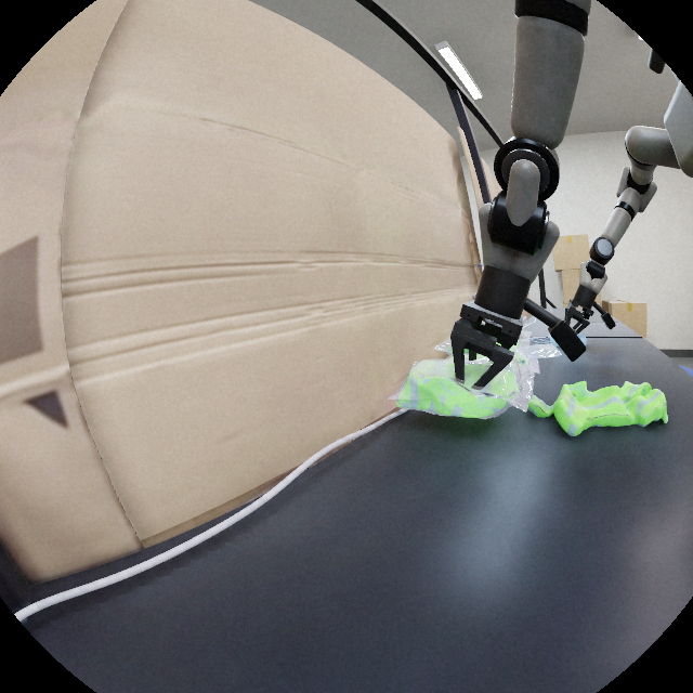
1. quick check: the white cable @ (139, 570) or the crumpled green striped cloth @ (570, 409) closer to cam?
the white cable
2. quick check: the filled bag @ (449, 392) or the brown cardboard sheet @ (472, 170) closer to cam?
the filled bag
3. Assess if point (615, 476) is at a larger distance from the camera than point (432, 149). Write 1 for yes and 0 for no.
0
